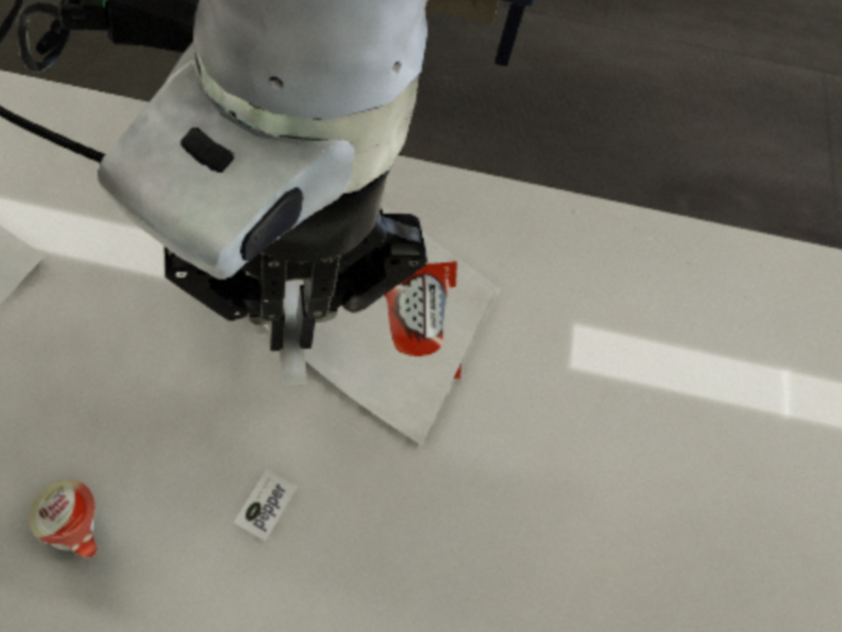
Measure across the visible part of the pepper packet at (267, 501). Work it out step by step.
Physical size ≈ 3.4 cm
Edges: (249, 531), (281, 478)
Apparent size = sqrt((281 - 249)^2 + (531 - 478)^2) = 62 px
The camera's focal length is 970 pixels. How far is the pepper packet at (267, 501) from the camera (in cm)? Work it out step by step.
Distance = focal length * physical size / apparent size = 970 * 3.4 / 62 = 53.2 cm
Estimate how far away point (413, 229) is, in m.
0.485
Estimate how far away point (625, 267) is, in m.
0.651
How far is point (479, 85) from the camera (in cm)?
191.1
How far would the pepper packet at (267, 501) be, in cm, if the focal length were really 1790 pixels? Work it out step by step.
Distance = focal length * physical size / apparent size = 1790 * 3.4 / 62 = 98.2 cm
